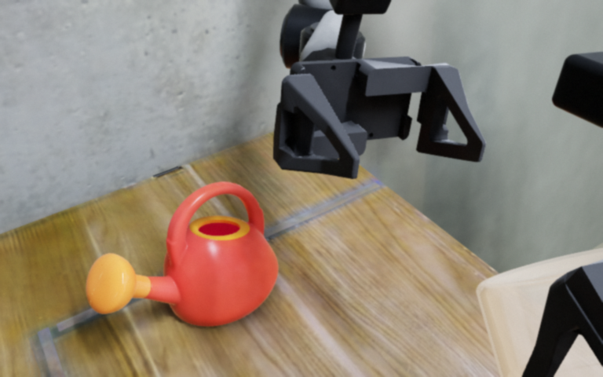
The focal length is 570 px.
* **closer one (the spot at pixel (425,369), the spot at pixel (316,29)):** the spot at pixel (316,29)
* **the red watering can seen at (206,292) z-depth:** 607 millimeters
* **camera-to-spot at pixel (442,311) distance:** 632 millimeters
